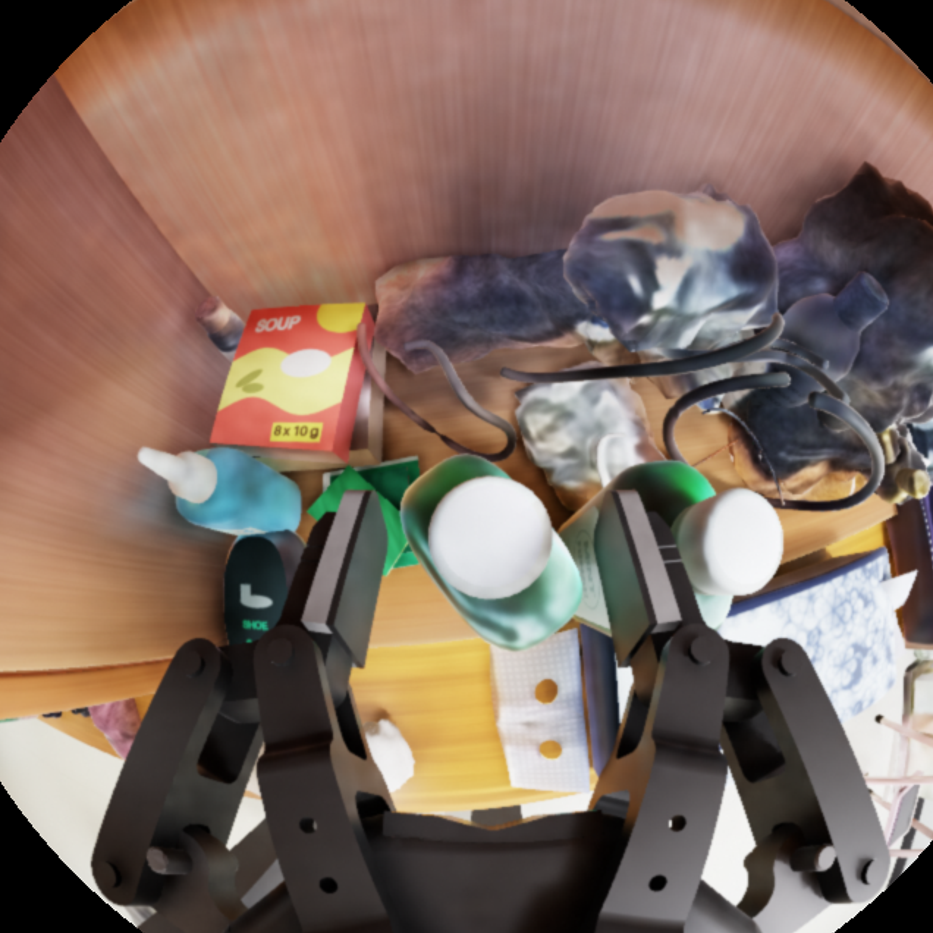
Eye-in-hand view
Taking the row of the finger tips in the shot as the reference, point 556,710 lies below it.
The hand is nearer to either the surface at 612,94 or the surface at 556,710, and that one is the surface at 556,710.
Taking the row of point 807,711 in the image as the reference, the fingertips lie above it.
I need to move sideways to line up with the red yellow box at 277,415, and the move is 14 cm left.
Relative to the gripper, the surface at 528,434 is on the right.
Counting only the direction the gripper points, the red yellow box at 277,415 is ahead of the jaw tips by 14 cm.
